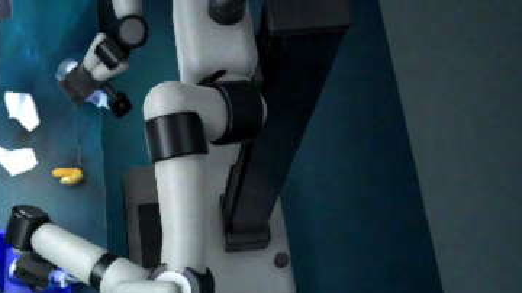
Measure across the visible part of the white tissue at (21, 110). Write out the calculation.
Real span ≈ 6.2 cm
Opposite edges: (8, 114), (36, 107)
Span in the image = √((36 - 8)² + (114 - 107)²) = 29 px
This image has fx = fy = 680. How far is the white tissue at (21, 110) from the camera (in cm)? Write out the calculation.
Depth = focal length · real span / span in the image = 680 · 6.2 / 29 = 145.4 cm
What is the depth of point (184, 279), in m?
0.964
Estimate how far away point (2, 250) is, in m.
1.383
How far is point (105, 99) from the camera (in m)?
1.501
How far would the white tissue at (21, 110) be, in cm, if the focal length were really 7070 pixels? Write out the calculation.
Depth = focal length · real span / span in the image = 7070 · 6.2 / 29 = 1511.5 cm
